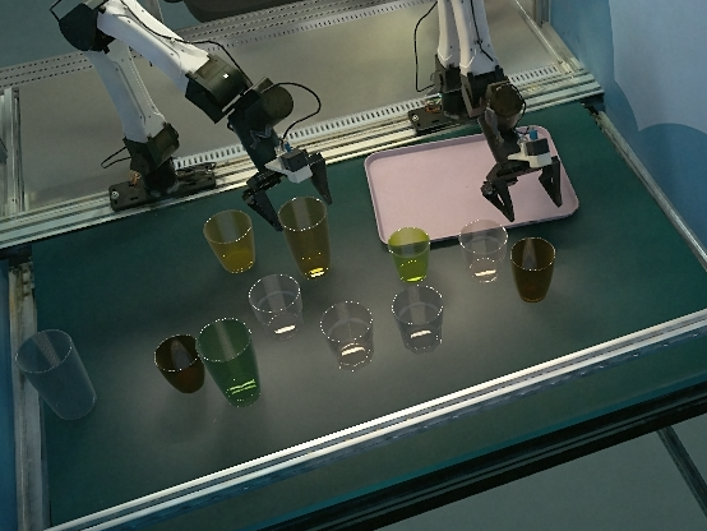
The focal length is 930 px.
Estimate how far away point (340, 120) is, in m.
1.966
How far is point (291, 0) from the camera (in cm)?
284.4
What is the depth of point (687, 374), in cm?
149.9
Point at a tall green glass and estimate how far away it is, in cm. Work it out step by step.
Position in the image: (231, 354)
Opposite edges: (206, 369), (256, 357)
Span in pixels = sqrt((256 - 206)**2 + (369 - 357)**2) = 51 px
True span ~ 7.5 cm
Depth = focal length * true span / span in pixels = 930 * 7.5 / 51 = 136.8 cm
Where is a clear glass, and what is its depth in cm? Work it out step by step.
Position in the image: (343, 322)
Opposite edges: (347, 301), (347, 370)
Span in pixels = 370 - 301 = 69 px
True span ~ 11.2 cm
Depth = focal length * true span / span in pixels = 930 * 11.2 / 69 = 151.0 cm
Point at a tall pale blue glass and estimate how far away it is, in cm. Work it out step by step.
Position in the image: (63, 384)
Opposite edges: (34, 333), (77, 418)
Span in pixels = sqrt((77 - 34)**2 + (418 - 333)**2) = 95 px
True span ~ 15.3 cm
Depth = focal length * true span / span in pixels = 930 * 15.3 / 95 = 149.8 cm
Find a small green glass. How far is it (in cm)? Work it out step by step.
Position in the image: (411, 244)
Opposite edges: (409, 227), (409, 283)
Span in pixels = 283 - 227 = 56 px
True span ~ 9.8 cm
Depth = focal length * true span / span in pixels = 930 * 9.8 / 56 = 162.8 cm
